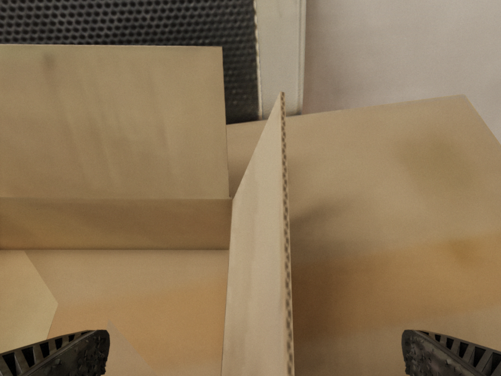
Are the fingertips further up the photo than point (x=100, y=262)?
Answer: no
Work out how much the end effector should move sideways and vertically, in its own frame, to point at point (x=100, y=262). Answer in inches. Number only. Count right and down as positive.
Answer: [-5.4, 1.9]
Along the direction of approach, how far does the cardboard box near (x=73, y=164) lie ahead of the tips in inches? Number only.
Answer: 5.0
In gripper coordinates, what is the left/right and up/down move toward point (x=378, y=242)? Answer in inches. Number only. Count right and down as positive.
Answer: [4.0, 1.4]
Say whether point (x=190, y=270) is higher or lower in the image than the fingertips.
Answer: higher
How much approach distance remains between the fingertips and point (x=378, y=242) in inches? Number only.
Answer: 8.1
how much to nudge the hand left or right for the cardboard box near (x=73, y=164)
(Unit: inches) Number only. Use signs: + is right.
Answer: -4.7
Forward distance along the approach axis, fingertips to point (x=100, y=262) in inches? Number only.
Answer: 7.5
